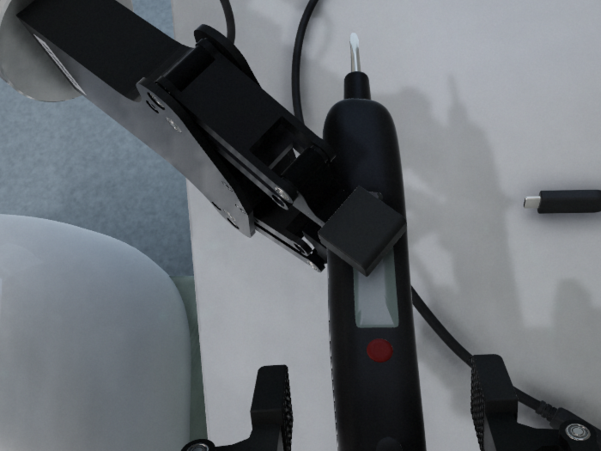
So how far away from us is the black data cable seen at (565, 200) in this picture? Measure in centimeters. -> approx. 29.4 centimeters
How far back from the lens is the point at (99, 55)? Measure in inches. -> approx. 8.4 inches
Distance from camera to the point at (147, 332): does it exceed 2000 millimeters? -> no
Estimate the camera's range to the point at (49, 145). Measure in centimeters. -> approx. 126.8 centimeters
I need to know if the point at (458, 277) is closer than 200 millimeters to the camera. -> no
